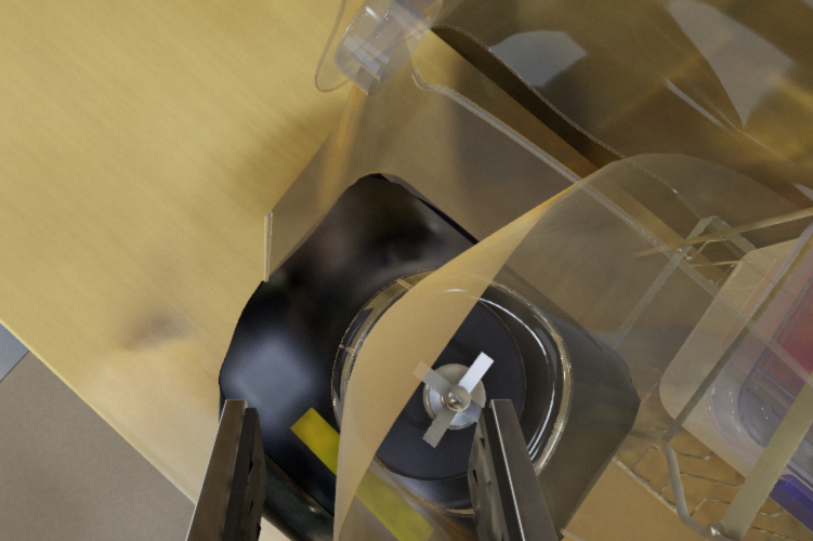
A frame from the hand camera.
Input: How far are the pincers' tips from pixel x=301, y=540 in m?
Output: 0.256
Input: Is the arm lined up on pixel x=376, y=255, give or take 0.05 meters? Answer yes or no.
Output: no
Input: tcp to pixel x=250, y=390 along the approach axis, how far
I need it in m.
Output: 0.140
Input: Should the hand be moved left or right to match up with pixel x=250, y=390?
Output: left
